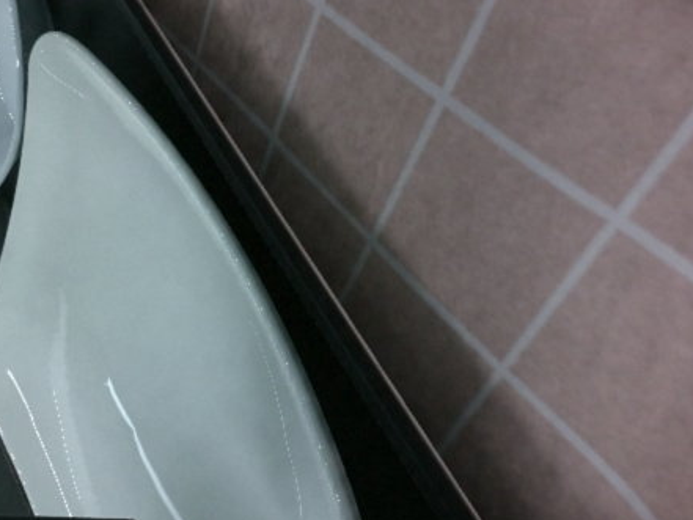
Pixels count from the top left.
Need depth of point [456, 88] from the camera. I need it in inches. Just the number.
5.3
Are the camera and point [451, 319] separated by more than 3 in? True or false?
True.
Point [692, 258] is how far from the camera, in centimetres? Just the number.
10.7
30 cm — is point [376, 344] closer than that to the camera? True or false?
True.
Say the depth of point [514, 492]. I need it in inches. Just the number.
5.3
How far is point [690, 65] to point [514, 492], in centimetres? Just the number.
9.1
